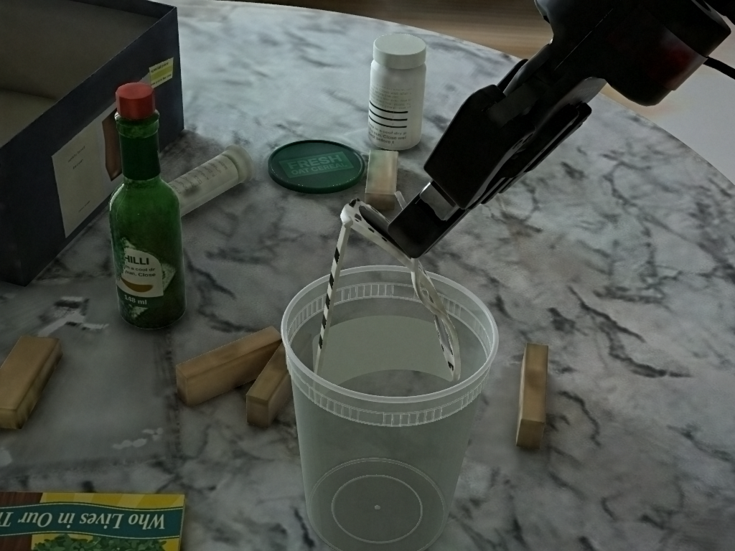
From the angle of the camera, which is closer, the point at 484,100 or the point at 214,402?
the point at 484,100

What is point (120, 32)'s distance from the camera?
1011 millimetres

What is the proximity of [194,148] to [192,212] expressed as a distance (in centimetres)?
10.6

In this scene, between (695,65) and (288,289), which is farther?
(288,289)

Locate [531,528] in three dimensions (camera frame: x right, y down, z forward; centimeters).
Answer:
(9.6, 14.9, 66.8)

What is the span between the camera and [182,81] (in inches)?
44.22

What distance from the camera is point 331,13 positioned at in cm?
127.9

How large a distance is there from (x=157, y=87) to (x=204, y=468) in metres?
0.402

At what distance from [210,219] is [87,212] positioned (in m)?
0.098

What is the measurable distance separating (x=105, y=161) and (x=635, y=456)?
1.553ft

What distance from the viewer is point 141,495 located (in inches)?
26.19

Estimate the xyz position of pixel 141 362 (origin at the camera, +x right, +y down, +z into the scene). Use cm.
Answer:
(-15.4, 5.9, 77.4)

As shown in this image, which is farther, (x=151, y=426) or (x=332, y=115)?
(x=332, y=115)

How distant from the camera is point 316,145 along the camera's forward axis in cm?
102.0

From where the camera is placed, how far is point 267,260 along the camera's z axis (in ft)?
2.882

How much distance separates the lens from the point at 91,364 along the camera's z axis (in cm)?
77.0

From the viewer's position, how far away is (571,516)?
2.220 ft

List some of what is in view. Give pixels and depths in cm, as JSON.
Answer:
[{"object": "white pill bottle", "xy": [386, 100], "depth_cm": 99.8}, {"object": "wooden block", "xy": [29, 356], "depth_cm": 74.9}, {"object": "green bottle", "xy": [143, 296], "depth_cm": 78.3}, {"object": "green round lid", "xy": [283, 166], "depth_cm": 98.7}]
